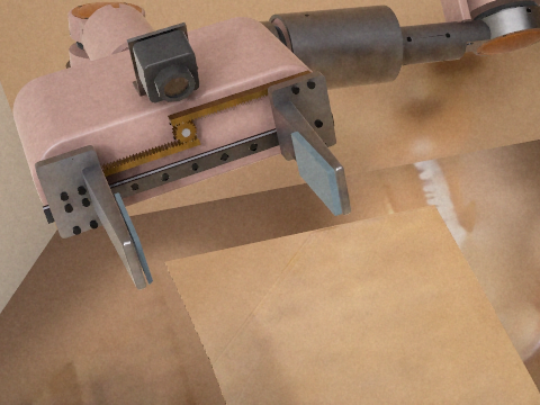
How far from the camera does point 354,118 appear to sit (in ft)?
5.799

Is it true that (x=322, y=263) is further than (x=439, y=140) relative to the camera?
No

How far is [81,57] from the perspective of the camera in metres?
0.601

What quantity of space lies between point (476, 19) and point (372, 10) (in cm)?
10.5

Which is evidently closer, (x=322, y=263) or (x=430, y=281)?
(x=430, y=281)

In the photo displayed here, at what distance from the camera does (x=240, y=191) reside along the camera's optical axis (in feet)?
6.097

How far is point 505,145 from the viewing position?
1.761 metres

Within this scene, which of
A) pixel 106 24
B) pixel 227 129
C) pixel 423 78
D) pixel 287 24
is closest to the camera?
pixel 227 129

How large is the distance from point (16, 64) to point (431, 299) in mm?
1162

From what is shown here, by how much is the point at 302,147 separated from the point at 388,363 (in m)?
0.473

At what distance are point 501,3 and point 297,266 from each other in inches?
16.83

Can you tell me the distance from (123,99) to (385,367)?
18.20 inches

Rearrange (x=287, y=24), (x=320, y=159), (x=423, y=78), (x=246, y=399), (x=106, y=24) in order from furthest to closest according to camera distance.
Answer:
(x=423, y=78) → (x=246, y=399) → (x=287, y=24) → (x=106, y=24) → (x=320, y=159)

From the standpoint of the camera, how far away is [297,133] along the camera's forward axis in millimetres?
395

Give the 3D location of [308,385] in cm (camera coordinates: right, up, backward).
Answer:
(3.5, -16.5, -81.9)

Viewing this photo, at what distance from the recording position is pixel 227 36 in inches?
18.81

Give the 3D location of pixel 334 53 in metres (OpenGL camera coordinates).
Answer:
(0.047, 0.107, -0.652)

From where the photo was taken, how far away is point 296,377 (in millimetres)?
835

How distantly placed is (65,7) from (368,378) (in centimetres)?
116.4

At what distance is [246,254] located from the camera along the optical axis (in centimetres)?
110.5

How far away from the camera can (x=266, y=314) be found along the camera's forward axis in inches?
37.70

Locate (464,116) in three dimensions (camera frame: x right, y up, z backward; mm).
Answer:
(375, 166, -1744)

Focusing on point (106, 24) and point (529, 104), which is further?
point (529, 104)
